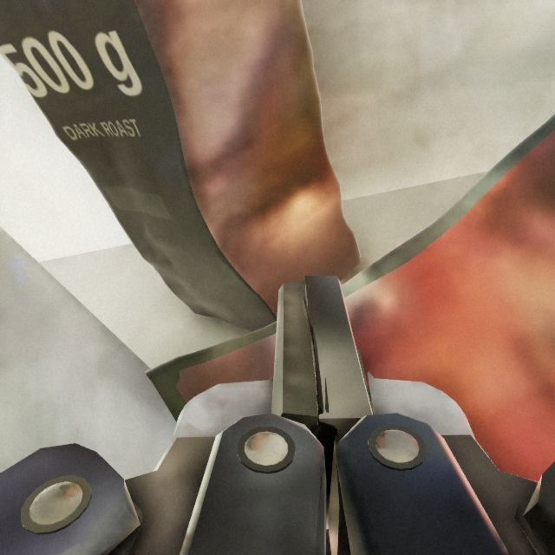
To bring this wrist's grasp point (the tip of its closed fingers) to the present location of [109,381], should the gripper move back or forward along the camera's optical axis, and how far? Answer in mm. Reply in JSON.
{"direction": "forward", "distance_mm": 35}

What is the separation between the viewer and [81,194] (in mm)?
248

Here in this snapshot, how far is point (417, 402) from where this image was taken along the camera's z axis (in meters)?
0.061

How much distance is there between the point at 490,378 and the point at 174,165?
97 mm

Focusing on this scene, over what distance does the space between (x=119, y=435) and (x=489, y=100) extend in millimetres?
177

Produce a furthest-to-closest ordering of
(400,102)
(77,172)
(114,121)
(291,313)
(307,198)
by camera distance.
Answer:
(77,172), (400,102), (307,198), (114,121), (291,313)

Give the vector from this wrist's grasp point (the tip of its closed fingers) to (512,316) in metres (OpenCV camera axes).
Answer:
(0.045, -0.001, 0.009)

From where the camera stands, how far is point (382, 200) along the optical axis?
0.732 feet

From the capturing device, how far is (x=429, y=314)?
0.106 metres

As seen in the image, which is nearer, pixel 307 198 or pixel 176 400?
pixel 176 400

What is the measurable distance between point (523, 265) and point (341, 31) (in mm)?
112

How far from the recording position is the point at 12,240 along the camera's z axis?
105mm

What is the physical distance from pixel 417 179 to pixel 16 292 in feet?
0.567

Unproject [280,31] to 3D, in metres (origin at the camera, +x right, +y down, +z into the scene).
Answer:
(0.001, -0.060, 0.118)

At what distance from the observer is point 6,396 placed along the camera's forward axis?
3.93 inches

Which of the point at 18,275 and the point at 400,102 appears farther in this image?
the point at 400,102

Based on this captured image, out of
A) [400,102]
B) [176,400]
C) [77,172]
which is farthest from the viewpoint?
[77,172]

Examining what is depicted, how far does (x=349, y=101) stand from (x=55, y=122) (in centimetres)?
11.0

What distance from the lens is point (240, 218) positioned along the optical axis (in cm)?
15.0

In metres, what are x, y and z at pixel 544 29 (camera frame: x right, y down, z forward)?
(0.092, -0.085, 0.164)

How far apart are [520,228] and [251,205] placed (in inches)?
3.01

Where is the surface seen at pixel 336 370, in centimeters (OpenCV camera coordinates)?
(0.8, 1.2, 6.3)

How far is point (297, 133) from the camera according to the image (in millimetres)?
142

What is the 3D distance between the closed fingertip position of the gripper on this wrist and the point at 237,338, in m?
0.024

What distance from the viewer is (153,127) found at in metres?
0.131

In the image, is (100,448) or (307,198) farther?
(307,198)

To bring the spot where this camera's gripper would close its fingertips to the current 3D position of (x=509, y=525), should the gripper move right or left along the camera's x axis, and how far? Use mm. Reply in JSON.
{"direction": "right", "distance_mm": 18}
